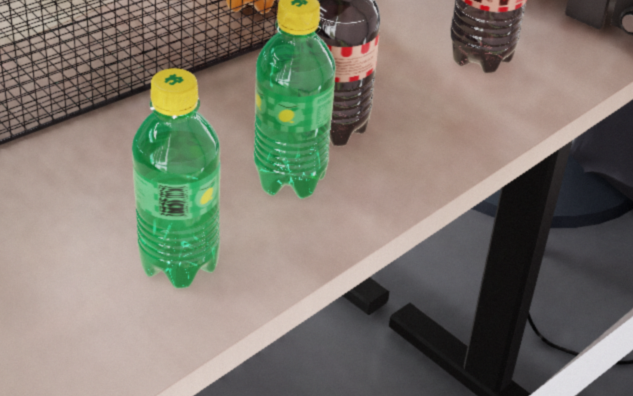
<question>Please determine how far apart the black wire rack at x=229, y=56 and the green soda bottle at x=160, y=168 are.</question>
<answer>31.4 centimetres</answer>
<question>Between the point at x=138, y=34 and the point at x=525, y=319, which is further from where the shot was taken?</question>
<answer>The point at x=525, y=319</answer>
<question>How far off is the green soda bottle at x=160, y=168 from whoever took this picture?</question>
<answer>74.2 centimetres</answer>
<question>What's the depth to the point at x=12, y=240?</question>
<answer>84.4 centimetres</answer>
